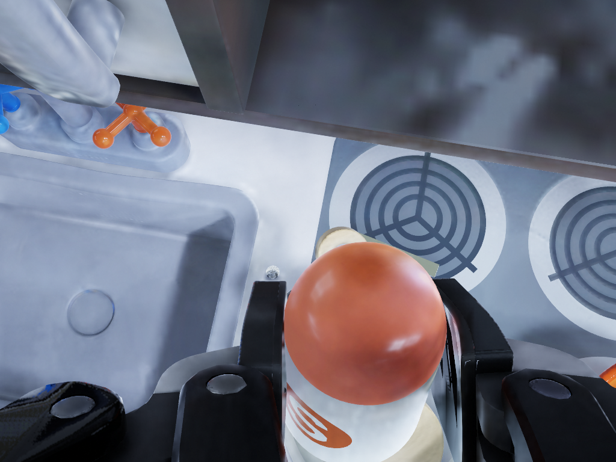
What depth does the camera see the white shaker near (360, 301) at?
9.0 cm
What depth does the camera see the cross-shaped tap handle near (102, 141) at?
33.5 cm
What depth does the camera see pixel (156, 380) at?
42.2 cm
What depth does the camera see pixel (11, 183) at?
41.1 cm
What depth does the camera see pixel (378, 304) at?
9.0 cm
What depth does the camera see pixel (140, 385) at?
42.1 cm
